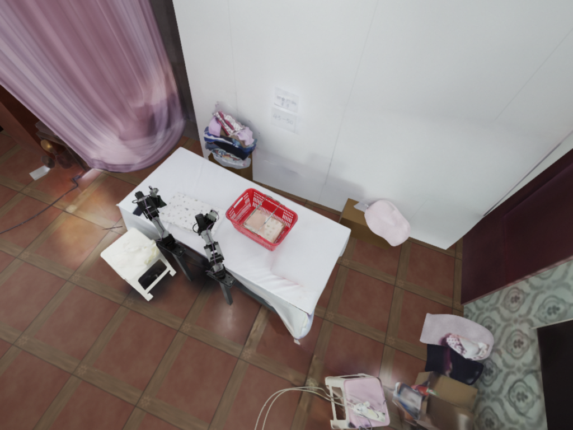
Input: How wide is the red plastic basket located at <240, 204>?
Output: 0.49 m.
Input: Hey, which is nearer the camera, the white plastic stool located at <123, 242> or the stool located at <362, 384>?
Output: The stool.
